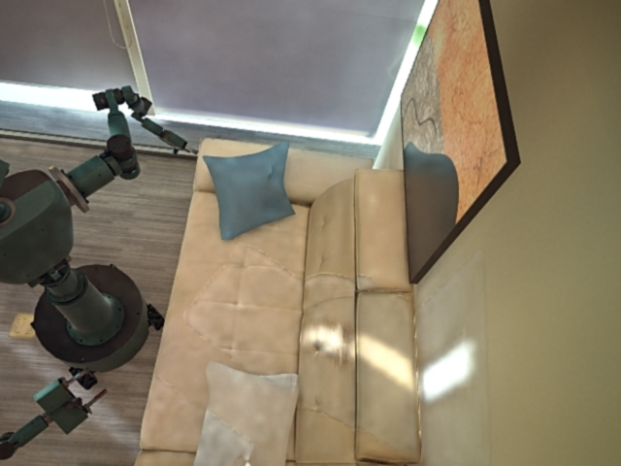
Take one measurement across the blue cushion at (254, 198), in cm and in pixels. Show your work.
True size ≈ 35.3 cm
Endpoints: (246, 154), (259, 226)
Size in the image = √((259 − 246)² + (226 − 154)²) = 73 px
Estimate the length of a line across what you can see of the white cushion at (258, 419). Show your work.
True size ≈ 34.9 cm
Endpoints: (204, 413), (292, 424)
Size in the image = √((292 − 204)² + (424 − 413)²) = 89 px
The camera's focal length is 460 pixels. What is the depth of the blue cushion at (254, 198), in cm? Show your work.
Distance from the camera = focal length × true size ÷ size in the image = 460 × 35.3 ÷ 73 = 222.4 cm
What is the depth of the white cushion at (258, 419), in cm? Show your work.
Distance from the camera = focal length × true size ÷ size in the image = 460 × 34.9 ÷ 89 = 180.4 cm
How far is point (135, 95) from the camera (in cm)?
176.6
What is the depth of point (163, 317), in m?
2.346
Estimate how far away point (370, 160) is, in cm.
246.9
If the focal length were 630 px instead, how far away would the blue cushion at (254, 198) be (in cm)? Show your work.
Distance from the camera = focal length × true size ÷ size in the image = 630 × 35.3 ÷ 73 = 304.6 cm
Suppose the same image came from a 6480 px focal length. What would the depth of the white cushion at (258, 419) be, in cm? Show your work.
Distance from the camera = focal length × true size ÷ size in the image = 6480 × 34.9 ÷ 89 = 2541.0 cm
